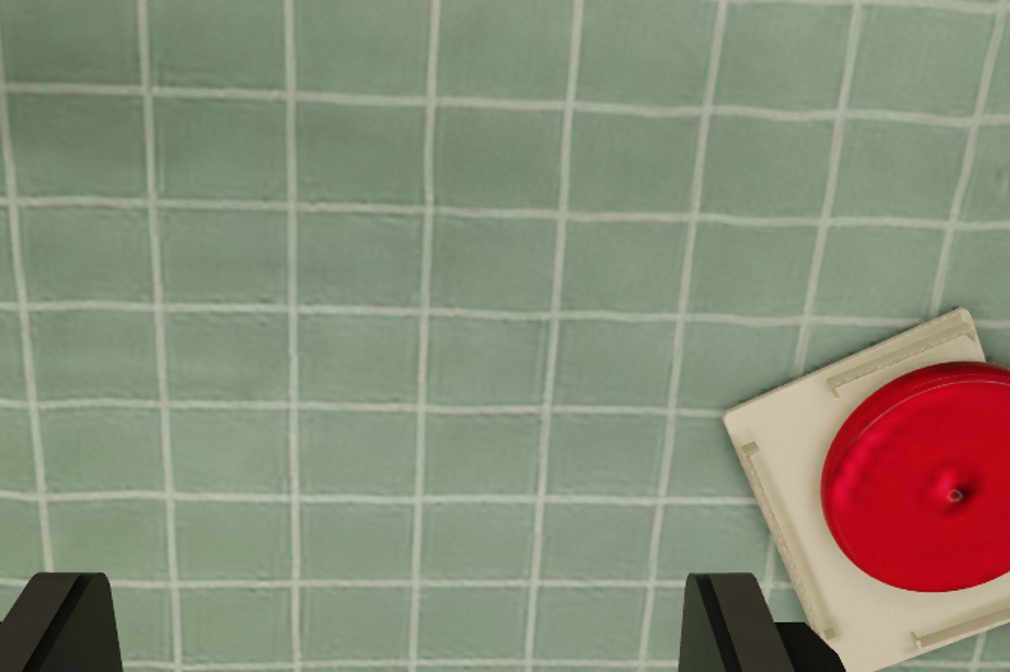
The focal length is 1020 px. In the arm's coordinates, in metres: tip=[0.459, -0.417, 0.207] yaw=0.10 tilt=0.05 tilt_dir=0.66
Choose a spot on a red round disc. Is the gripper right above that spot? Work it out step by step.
Red round disc: pixel (897, 461)
Spot straight below the gripper: (421, 153)
Gap right in the image ≈ 0.175 m
Gap up in the image ≈ -0.116 m
Image right, in the arm's axes = (cos(yaw), sin(yaw)) = (cos(0.10), sin(0.10)) = (0.995, 0.100)
Image up, in the arm's axes = (-sin(yaw), cos(yaw)) = (-0.100, 0.995)
Move = gap right × image right + gap up × image up = 0.175 × (0.995, 0.100) + (-0.116) × (-0.100, 0.995) = (0.186, -0.098) m
New position = tip + move = (0.459, -0.417) + (0.186, -0.098) = (0.645, -0.515) m
Distance to move = √(0.186² + (-0.098)²) = 0.210 m
Lined up (within 0.02 m)? 0.210 ≥ 0.02, so no
